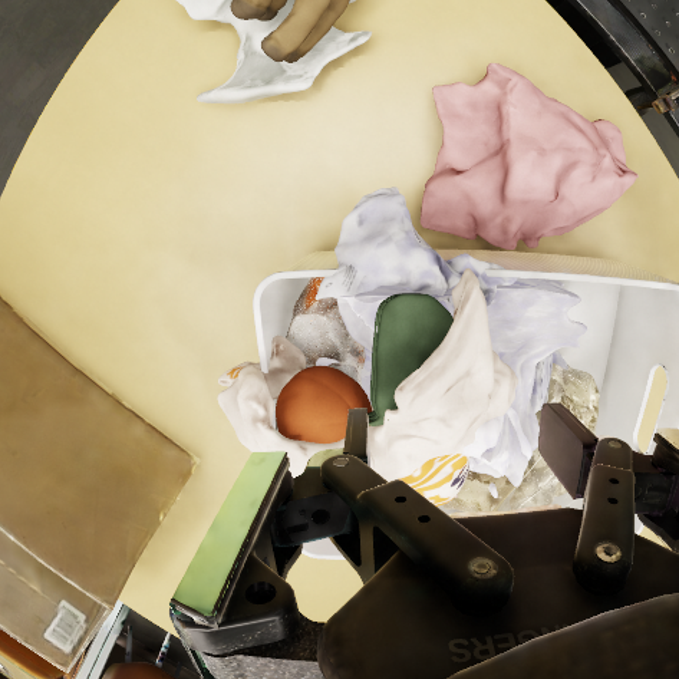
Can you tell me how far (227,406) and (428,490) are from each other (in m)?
0.179

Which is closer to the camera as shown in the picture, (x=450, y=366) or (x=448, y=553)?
(x=448, y=553)

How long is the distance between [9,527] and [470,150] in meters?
0.586

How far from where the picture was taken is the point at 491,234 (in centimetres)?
39.4

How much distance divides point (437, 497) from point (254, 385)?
0.626 ft

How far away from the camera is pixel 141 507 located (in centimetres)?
45.0

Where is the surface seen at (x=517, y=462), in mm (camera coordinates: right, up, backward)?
(156, -106, -344)

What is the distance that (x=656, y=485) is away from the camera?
9.9cm

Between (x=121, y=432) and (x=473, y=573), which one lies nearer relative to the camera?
(x=473, y=573)

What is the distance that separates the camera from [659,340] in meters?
0.350

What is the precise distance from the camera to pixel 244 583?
2.78 inches

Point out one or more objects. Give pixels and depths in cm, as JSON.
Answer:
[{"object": "pale printed cloth", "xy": [437, 415], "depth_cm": 28.0}, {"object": "brown cardboard box", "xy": [85, 485], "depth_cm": 41.8}, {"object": "pink cloth", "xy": [554, 168], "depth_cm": 32.4}]

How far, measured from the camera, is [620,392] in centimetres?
42.4

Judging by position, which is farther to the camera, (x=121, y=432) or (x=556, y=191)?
(x=121, y=432)

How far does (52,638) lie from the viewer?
1.562ft

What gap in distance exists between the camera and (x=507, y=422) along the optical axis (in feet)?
1.194

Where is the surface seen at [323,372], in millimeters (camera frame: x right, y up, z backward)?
(-11, -23, -305)

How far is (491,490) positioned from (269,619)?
35.9 cm
